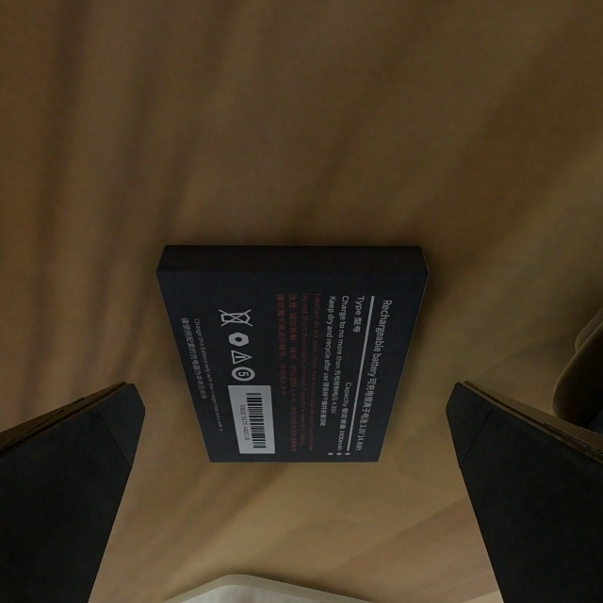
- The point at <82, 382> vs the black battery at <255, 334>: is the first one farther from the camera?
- Yes.
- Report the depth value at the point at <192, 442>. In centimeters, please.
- About 14.0 cm.
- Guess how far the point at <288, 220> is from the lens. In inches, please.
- About 3.3 in.
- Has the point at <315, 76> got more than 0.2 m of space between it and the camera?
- No.
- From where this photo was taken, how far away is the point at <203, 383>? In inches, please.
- About 4.1 in.
